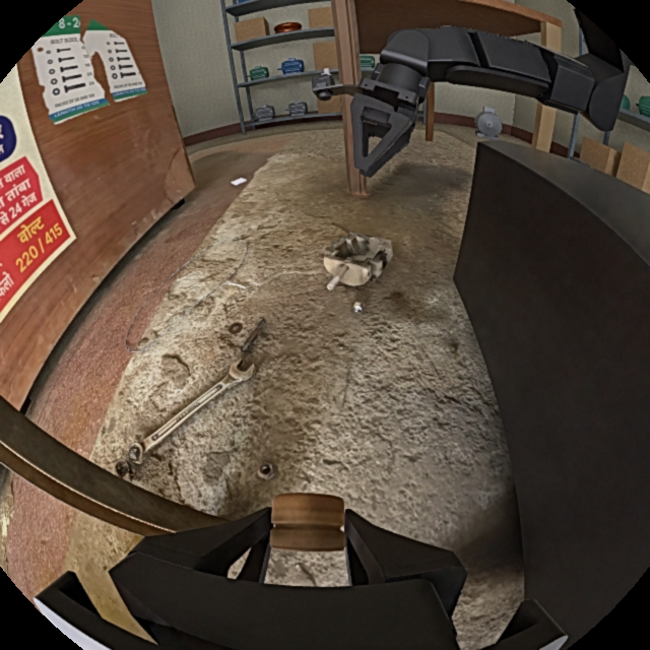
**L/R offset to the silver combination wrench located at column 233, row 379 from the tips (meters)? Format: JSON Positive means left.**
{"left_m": 0.113}

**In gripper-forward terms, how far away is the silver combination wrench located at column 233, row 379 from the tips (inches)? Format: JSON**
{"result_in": 9.3}

